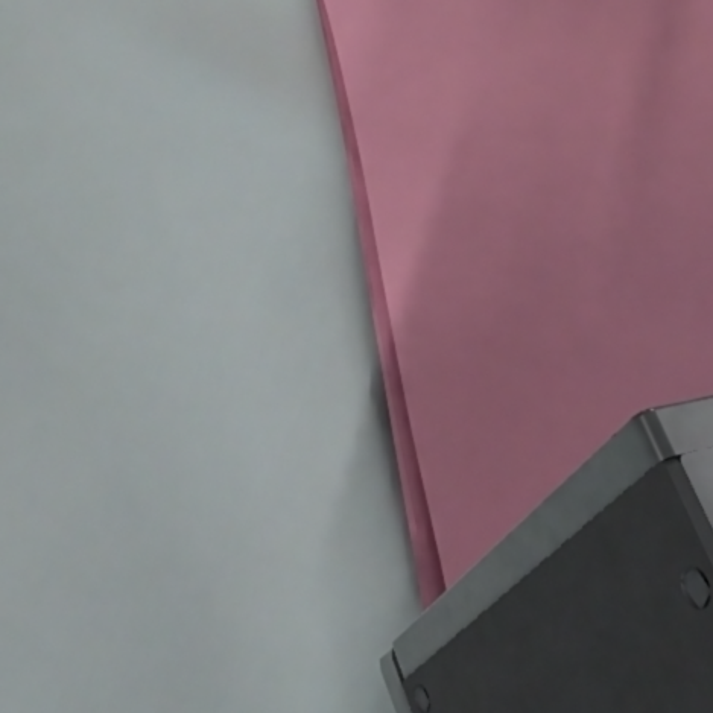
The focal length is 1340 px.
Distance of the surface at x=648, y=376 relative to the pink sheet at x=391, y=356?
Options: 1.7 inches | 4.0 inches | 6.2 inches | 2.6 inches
2.6 inches
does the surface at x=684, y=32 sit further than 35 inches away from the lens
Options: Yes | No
No
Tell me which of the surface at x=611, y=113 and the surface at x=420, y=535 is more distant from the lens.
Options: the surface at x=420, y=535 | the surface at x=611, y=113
the surface at x=611, y=113
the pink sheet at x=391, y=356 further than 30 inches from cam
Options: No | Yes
No
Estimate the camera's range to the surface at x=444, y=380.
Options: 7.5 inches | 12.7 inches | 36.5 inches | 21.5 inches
12.7 inches
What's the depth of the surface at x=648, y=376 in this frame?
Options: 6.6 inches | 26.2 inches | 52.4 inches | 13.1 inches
13.1 inches
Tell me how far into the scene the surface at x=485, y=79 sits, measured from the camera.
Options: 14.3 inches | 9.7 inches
14.3 inches
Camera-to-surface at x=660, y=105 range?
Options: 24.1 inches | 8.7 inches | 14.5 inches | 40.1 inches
14.5 inches
